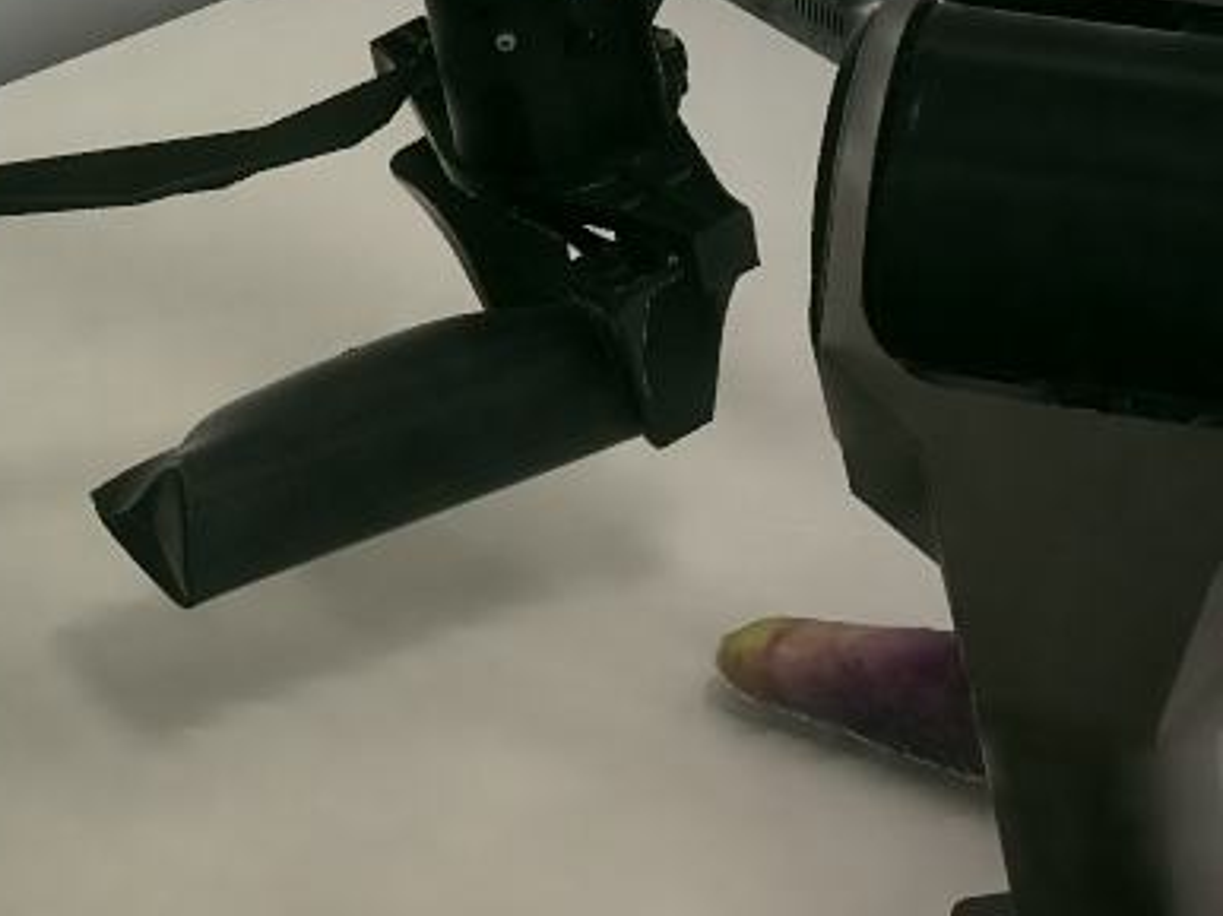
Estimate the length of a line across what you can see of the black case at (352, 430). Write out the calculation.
Physical size ≈ 5.5 cm
Opposite edges: (326, 360), (391, 532)
Apparent size = √((391 − 326)² + (532 − 360)²) = 184 px
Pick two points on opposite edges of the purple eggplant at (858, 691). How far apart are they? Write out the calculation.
Physical size ≈ 3.2 cm
Opposite edges: (844, 732), (881, 625)
Apparent size = √((881 − 844)² + (732 − 625)²) = 113 px
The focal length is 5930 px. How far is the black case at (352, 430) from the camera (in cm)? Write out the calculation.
Distance from the camera = focal length × physical size / apparent size = 5930 × 5.5 / 184 = 177.3 cm
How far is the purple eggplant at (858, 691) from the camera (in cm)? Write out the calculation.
Distance from the camera = focal length × physical size / apparent size = 5930 × 3.2 / 113 = 167.9 cm
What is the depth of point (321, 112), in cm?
169.9
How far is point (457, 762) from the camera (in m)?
1.700
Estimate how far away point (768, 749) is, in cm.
169.8
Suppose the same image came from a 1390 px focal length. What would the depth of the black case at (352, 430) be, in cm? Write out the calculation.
Distance from the camera = focal length × physical size / apparent size = 1390 × 5.5 / 184 = 41.5 cm
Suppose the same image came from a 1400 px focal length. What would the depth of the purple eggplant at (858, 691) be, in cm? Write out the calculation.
Distance from the camera = focal length × physical size / apparent size = 1400 × 3.2 / 113 = 39.6 cm
